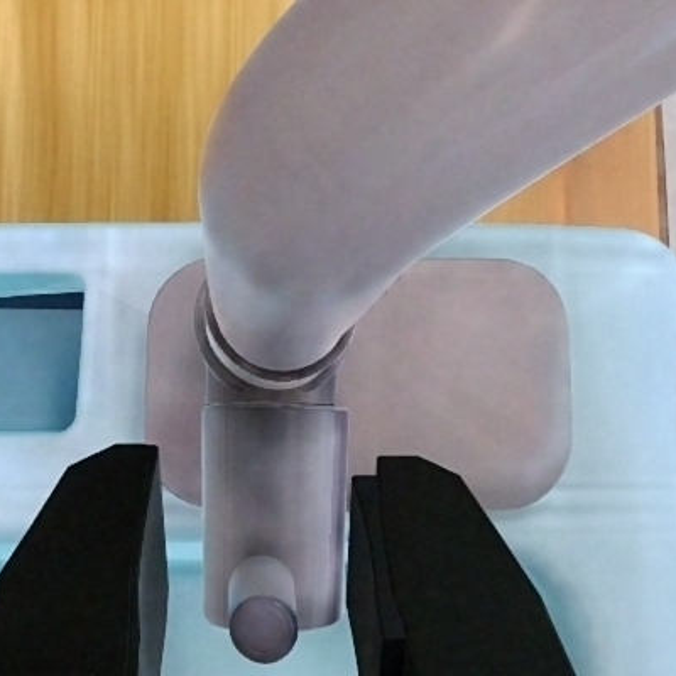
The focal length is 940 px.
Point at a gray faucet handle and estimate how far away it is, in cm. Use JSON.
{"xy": [283, 507], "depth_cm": 14.9}
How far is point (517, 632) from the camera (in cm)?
9.4
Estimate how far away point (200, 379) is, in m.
0.193
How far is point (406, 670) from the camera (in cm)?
9.4
